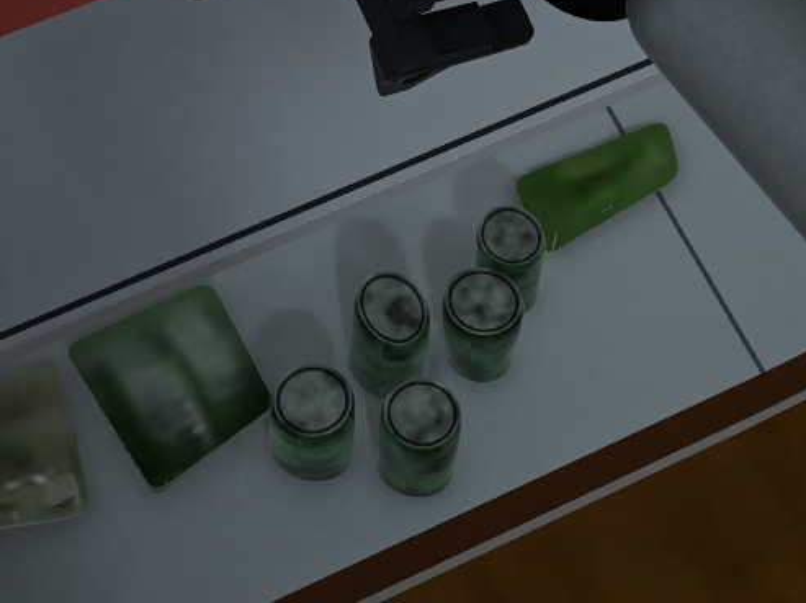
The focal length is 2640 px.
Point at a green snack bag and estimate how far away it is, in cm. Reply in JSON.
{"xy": [169, 394], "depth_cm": 207.1}
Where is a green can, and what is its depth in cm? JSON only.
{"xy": [483, 347], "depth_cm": 206.2}
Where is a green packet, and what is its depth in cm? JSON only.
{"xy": [586, 187], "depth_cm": 221.4}
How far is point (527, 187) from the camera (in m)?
2.211
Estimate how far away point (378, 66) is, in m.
1.047
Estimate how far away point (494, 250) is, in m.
2.077
